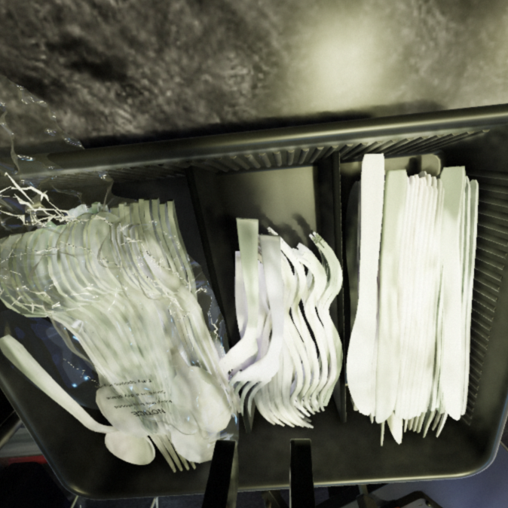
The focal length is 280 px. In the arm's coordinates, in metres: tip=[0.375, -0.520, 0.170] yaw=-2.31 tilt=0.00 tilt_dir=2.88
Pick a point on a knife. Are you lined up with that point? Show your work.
Knife: at (386, 404)
Going straight down, the gripper lands at: (271, 313)
Error right in the picture ~ 0.080 m
Error up in the picture ~ -0.071 m
Picture right, in the arm's axes = (cos(yaw), sin(yaw)) = (cos(-2.31), sin(-2.31)) = (-0.674, -0.739)
Picture up, in the arm's axes = (-sin(yaw), cos(yaw)) = (0.739, -0.674)
Move = error right * picture right + error up * picture up = 0.080 * (-0.674, -0.739) + (-0.071) * (0.739, -0.674) = (-0.106, -0.011) m
New position = tip + move = (0.375, -0.520) + (-0.106, -0.011) = (0.269, -0.531) m
Length of the move = sqrt((-0.106)**2 + (-0.011)**2) = 0.107 m
Lined up (within 0.02 m)? 0.107 >= 0.02, so no
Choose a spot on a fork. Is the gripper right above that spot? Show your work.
Fork: at (269, 257)
Going straight down, the gripper lands at: (271, 313)
Error right in the picture ~ 0.000 m
Error up in the picture ~ 0.045 m
Picture right, in the arm's axes = (cos(yaw), sin(yaw)) = (cos(-2.31), sin(-2.31)) = (-0.674, -0.739)
Picture up, in the arm's axes = (-sin(yaw), cos(yaw)) = (0.739, -0.674)
Move = error right * picture right + error up * picture up = 0.000 * (-0.674, -0.739) + 0.045 * (0.739, -0.674) = (0.033, -0.030) m
New position = tip + move = (0.375, -0.520) + (0.033, -0.030) = (0.408, -0.550) m
Length of the move = sqrt(0.033**2 + (-0.030)**2) = 0.045 m
Lined up (within 0.02 m)? 0.045 >= 0.02, so no
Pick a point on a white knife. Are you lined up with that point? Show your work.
White knife: at (362, 393)
Going straight down, the gripper lands at: (271, 313)
Error right in the picture ~ 0.062 m
Error up in the picture ~ -0.061 m
Picture right, in the arm's axes = (cos(yaw), sin(yaw)) = (cos(-2.31), sin(-2.31)) = (-0.674, -0.739)
Picture up, in the arm's axes = (-sin(yaw), cos(yaw)) = (0.739, -0.674)
Move = error right * picture right + error up * picture up = 0.062 * (-0.674, -0.739) + (-0.061) * (0.739, -0.674) = (-0.087, -0.005) m
New position = tip + move = (0.375, -0.520) + (-0.087, -0.005) = (0.288, -0.525) m
Length of the move = sqrt((-0.087)**2 + (-0.005)**2) = 0.087 m
Lined up (within 0.02 m)? 0.087 >= 0.02, so no
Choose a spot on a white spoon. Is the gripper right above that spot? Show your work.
White spoon: at (132, 448)
Going straight down, the gripper lands at: (271, 313)
Error right in the picture ~ -0.110 m
Error up in the picture ~ -0.121 m
Picture right, in the arm's axes = (cos(yaw), sin(yaw)) = (cos(-2.31), sin(-2.31)) = (-0.674, -0.739)
Picture up, in the arm's axes = (-sin(yaw), cos(yaw)) = (0.739, -0.674)
Move = error right * picture right + error up * picture up = -0.110 * (-0.674, -0.739) + (-0.121) * (0.739, -0.674) = (-0.015, 0.163) m
New position = tip + move = (0.375, -0.520) + (-0.015, 0.163) = (0.360, -0.357) m
Length of the move = sqrt((-0.015)**2 + 0.163**2) = 0.164 m
Lined up (within 0.02 m)? 0.164 >= 0.02, so no
